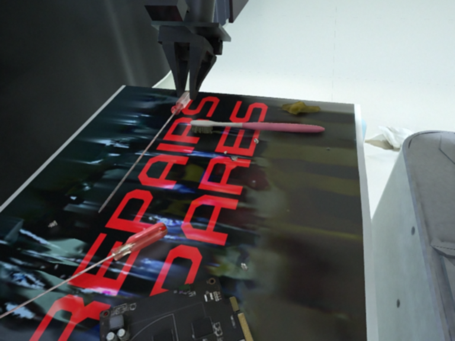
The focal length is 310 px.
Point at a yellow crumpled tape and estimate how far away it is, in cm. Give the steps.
Location: (291, 109)
Opposite edges: (281, 108), (318, 106)
Apparent span = √((318 - 281)² + (108 - 106)²) = 37 px
Physical span ≈ 5.6 cm
Depth = focal length · physical span / apparent span = 310 · 5.6 / 37 = 46.9 cm
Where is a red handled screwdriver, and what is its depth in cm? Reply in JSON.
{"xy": [140, 240], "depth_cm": 30.1}
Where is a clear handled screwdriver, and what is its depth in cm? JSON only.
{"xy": [182, 103], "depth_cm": 45.8}
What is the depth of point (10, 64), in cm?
43.8
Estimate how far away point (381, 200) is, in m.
0.444
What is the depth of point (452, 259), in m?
0.276
